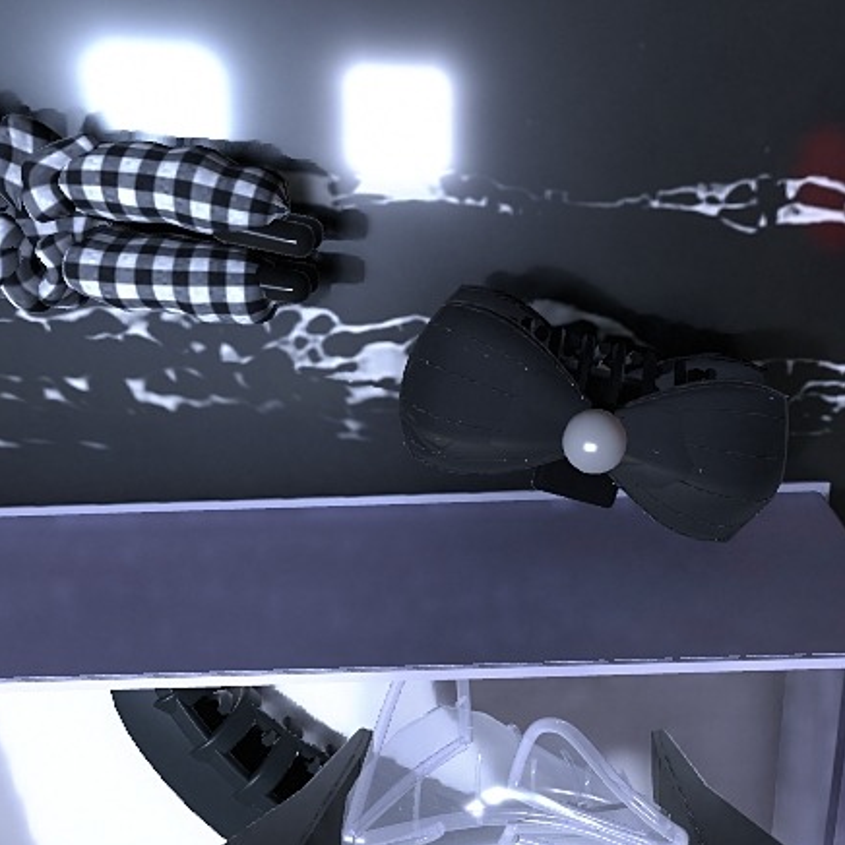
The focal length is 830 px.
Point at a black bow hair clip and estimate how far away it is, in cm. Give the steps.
Pixel: (702, 411)
Opposite edges: (407, 362), (784, 466)
Span in the image = sqrt((784 - 407)^2 + (466 - 362)^2) = 391 px
Actual span ≈ 7.0 cm
Distance = focal length * actual span / span in the image = 830 * 7.0 / 391 = 14.9 cm
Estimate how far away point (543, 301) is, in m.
0.175
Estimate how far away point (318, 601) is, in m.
0.154
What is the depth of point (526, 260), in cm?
17.2
